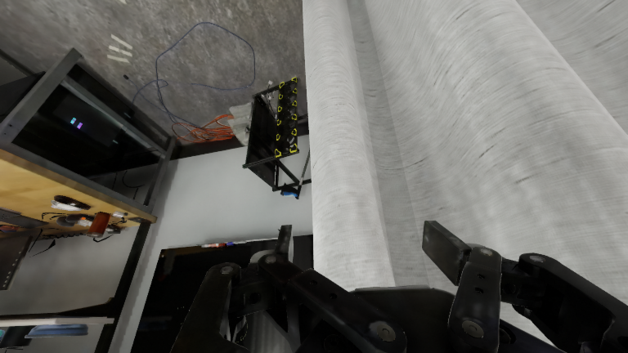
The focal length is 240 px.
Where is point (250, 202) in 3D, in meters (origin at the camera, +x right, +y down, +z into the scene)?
(-0.455, 0.185, 1.701)

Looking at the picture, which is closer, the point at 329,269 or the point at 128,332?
the point at 329,269

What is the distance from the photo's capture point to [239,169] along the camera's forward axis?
74.40 inches

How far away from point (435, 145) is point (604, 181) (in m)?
0.16

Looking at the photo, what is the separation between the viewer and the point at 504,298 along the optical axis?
0.11 metres

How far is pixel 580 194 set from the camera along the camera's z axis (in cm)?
15.8

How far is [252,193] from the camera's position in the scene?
5.703 feet

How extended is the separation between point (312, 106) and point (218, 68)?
152.2cm

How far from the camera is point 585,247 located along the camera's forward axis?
151 millimetres

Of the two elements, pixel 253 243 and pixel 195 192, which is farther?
pixel 195 192

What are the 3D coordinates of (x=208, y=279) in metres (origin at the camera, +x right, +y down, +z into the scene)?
(-0.042, 0.041, 0.094)

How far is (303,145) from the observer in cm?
184.5

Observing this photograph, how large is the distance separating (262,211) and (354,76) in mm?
1368

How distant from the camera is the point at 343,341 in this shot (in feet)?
0.24

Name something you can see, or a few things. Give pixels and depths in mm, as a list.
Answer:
- reddish-orange tumbler [96,225]: 1511 mm

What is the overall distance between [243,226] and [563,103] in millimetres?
1631

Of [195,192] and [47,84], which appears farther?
[195,192]

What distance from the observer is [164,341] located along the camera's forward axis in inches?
52.09
